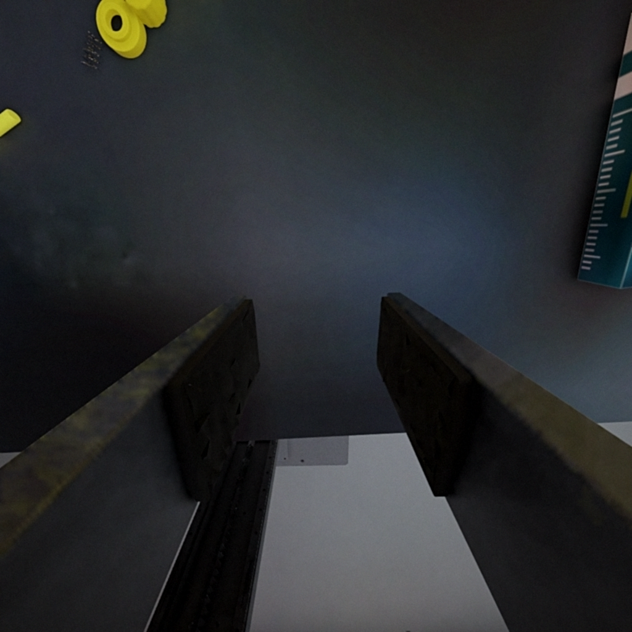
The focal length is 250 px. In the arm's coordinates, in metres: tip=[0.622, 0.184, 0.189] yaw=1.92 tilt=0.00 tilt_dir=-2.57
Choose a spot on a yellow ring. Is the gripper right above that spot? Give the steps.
Yellow ring: at (121, 43)
Spot straight below the gripper: (316, 270)
Gap right in the image ≈ -0.104 m
Gap up in the image ≈ 0.128 m
Image right, in the arm's axes = (cos(yaw), sin(yaw)) = (cos(1.92), sin(1.92)) = (-0.342, 0.940)
Image up, in the arm's axes = (-sin(yaw), cos(yaw)) = (-0.940, -0.342)
Move = gap right × image right + gap up × image up = -0.104 × (-0.342, 0.940) + 0.128 × (-0.940, -0.342) = (-0.085, -0.142) m
New position = tip + move = (0.622, 0.184) + (-0.085, -0.142) = (0.537, 0.042) m
Distance to move = √((-0.085)² + (-0.142)²) = 0.165 m
Lined up (within 0.02 m)? 0.165 ≥ 0.02, so no
